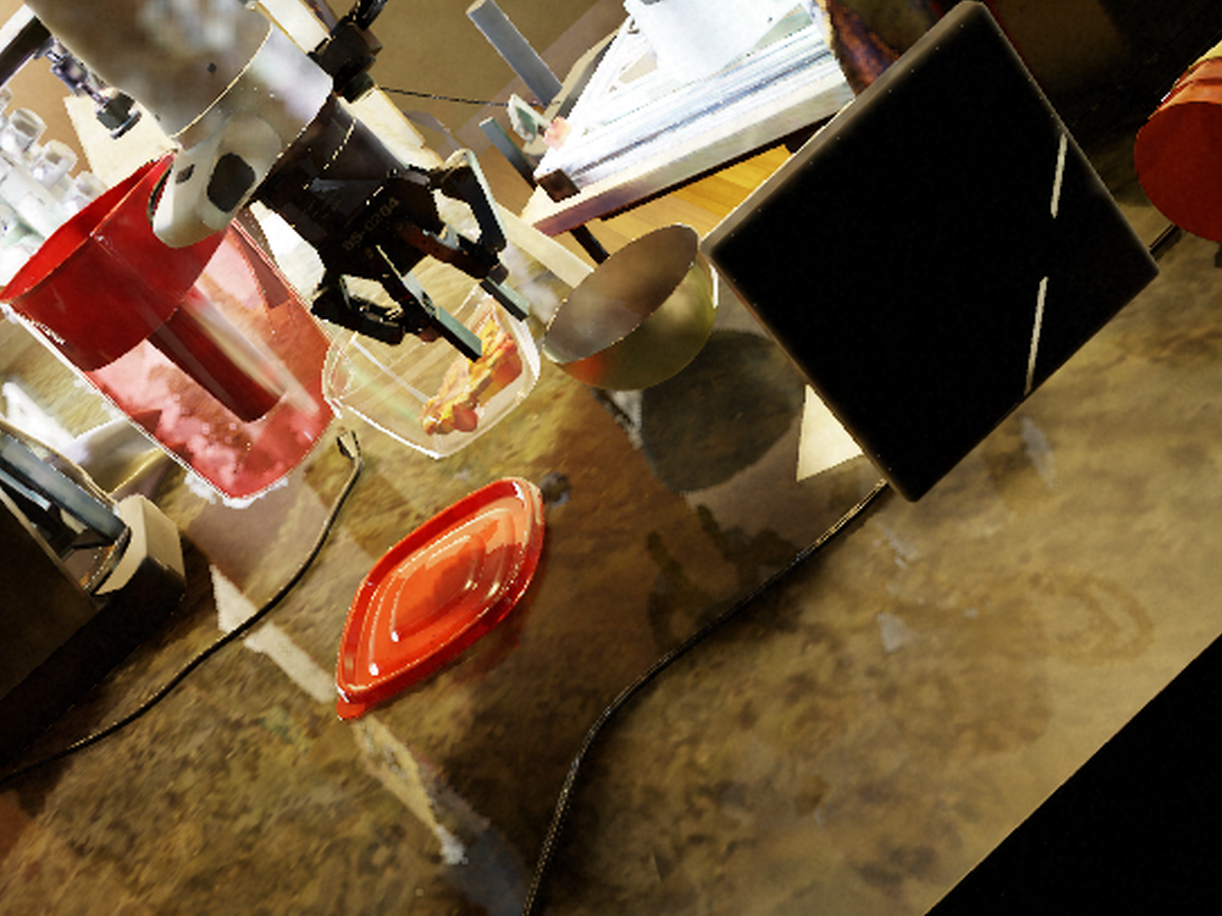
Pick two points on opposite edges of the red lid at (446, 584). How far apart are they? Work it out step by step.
True size ≈ 16.2 cm
Opposite edges: (337, 666), (542, 513)
Size in pixels = √((542 - 337)² + (666 - 513)²) = 256 px
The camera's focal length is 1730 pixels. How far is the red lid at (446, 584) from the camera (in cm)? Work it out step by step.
Depth = focal length · true size / size in pixels = 1730 · 16.2 / 256 = 109.5 cm
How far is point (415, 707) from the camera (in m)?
1.00
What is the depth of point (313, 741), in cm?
104.9
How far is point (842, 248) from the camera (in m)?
0.55
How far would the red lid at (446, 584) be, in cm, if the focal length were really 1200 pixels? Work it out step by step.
Depth = focal length · true size / size in pixels = 1200 · 16.2 / 256 = 75.9 cm
